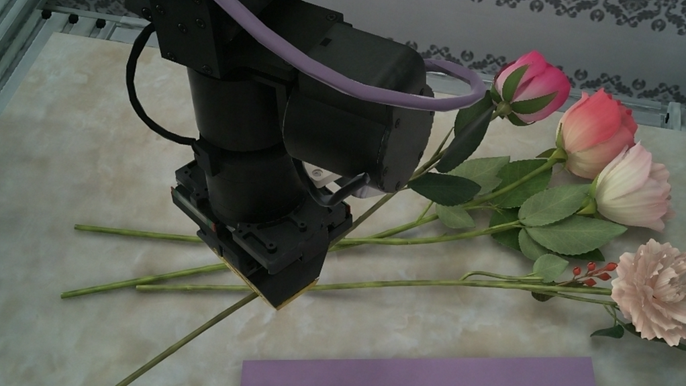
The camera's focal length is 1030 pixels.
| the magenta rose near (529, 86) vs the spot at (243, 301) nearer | spot at (243, 301) |
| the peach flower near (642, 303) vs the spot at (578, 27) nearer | peach flower near (642, 303) |
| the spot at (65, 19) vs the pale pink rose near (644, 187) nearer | pale pink rose near (644, 187) |
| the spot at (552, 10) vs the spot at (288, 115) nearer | spot at (288, 115) |
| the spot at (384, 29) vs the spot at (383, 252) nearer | spot at (383, 252) |
